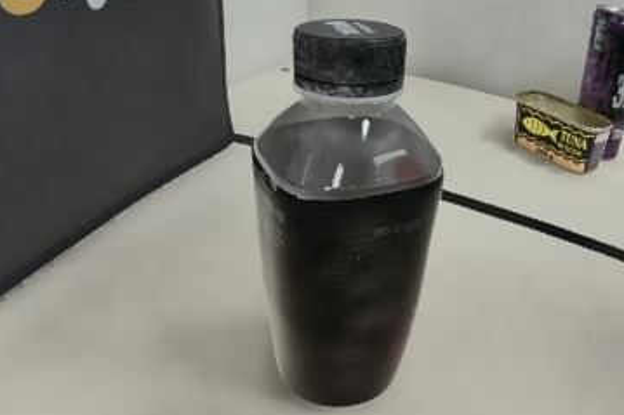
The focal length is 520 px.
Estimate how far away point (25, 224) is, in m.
0.303
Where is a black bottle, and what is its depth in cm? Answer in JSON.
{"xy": [372, 210], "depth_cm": 17.2}
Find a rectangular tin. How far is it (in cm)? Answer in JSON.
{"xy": [558, 144], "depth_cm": 43.8}
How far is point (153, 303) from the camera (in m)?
0.309
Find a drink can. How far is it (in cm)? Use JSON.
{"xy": [617, 72], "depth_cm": 40.3}
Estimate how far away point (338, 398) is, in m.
0.238
